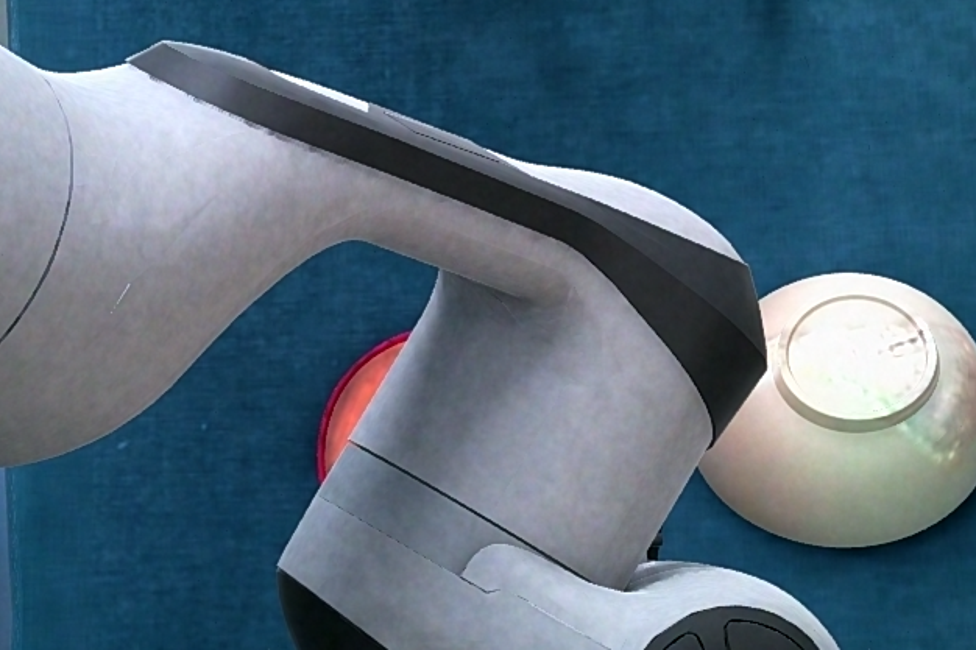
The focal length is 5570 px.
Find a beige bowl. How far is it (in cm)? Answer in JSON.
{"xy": [845, 471], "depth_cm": 211.0}
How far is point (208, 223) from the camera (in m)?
1.531
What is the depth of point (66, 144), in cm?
149.5
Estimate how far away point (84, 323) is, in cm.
149.8
